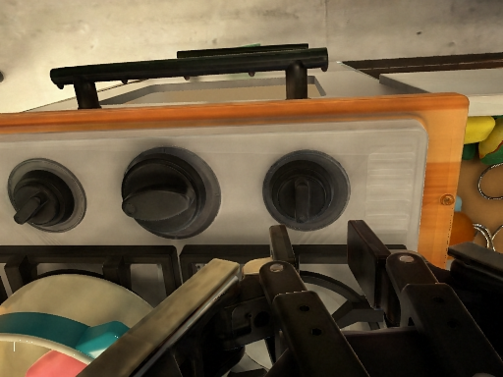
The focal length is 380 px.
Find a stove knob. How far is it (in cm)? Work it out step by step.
Position in the image: (302, 189)
Opposite edges: (279, 212), (324, 167)
Size in pixels = √((324 − 279)² + (212 − 167)²) = 64 px
Actual size ≈ 3.5 cm
Distance from the camera = focal length × actual size ÷ size in pixels = 380 × 3.5 ÷ 64 = 20.8 cm
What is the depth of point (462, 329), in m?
0.08
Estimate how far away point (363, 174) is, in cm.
21.4
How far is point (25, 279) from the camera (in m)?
0.24
